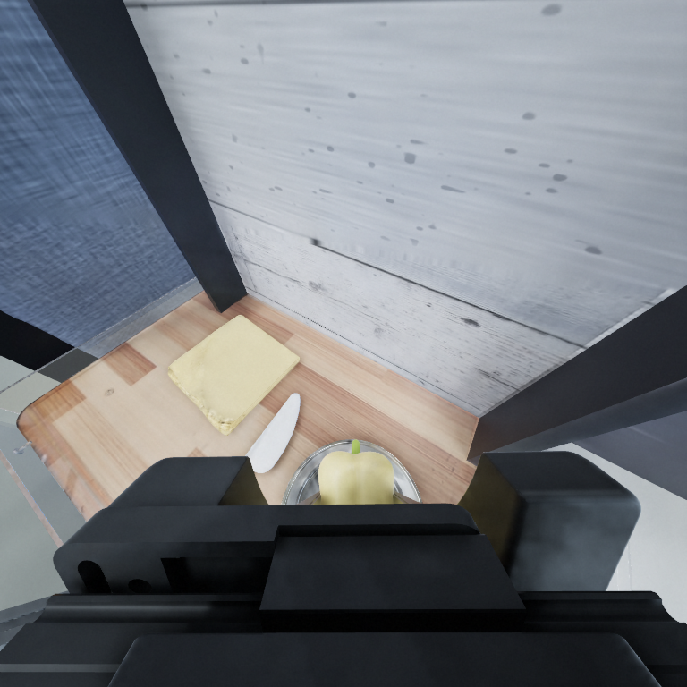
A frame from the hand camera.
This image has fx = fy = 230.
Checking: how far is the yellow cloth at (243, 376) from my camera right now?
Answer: Approx. 244 millimeters.
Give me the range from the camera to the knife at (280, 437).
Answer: Approx. 207 millimeters.
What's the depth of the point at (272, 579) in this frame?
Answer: Approx. 28 millimeters.
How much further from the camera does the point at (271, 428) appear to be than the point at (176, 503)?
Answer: Approx. 174 millimeters.
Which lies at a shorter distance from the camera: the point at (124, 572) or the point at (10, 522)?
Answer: The point at (124, 572).
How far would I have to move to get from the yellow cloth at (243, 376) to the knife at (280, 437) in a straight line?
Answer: Approx. 80 millimeters.
